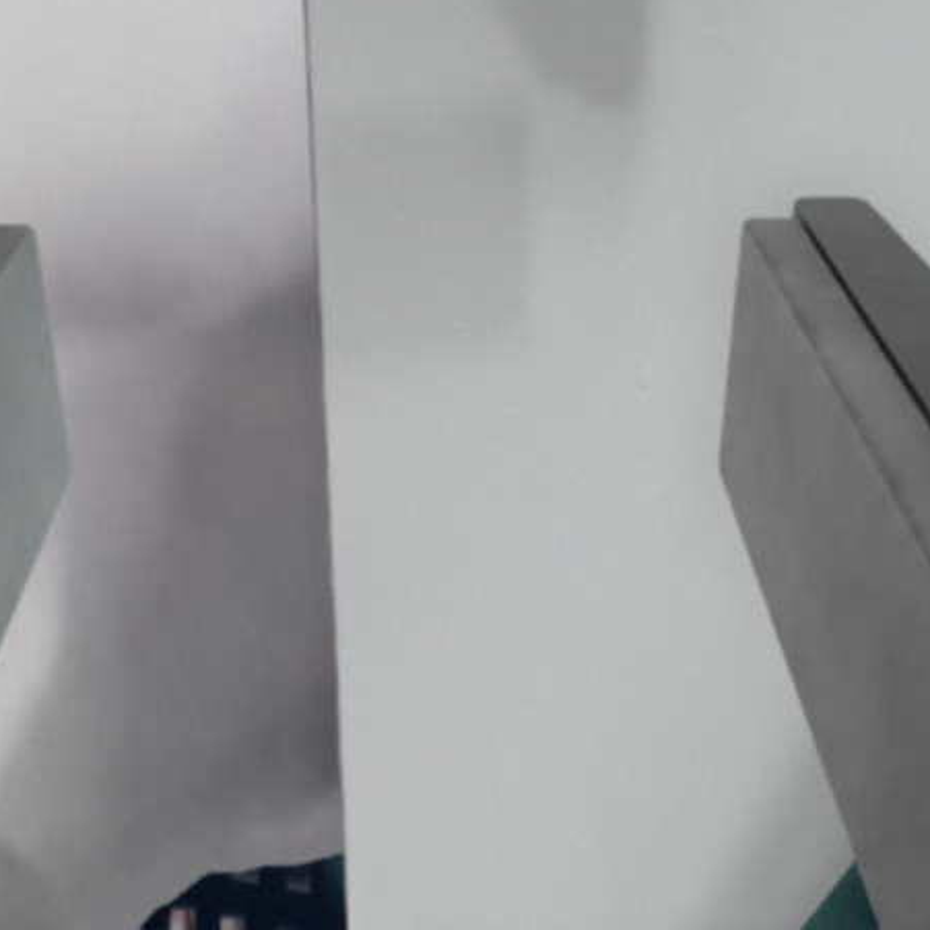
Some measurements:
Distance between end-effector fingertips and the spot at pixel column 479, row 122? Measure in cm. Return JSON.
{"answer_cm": 2.7}
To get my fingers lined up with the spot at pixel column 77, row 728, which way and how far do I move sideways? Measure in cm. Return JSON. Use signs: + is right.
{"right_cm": -3.3}
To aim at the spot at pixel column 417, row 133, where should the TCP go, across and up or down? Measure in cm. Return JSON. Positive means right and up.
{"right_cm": 0.1, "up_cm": 0.6}
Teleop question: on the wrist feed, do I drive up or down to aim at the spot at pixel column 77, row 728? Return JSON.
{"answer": "down"}
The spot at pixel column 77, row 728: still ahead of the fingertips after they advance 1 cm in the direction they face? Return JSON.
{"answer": true}
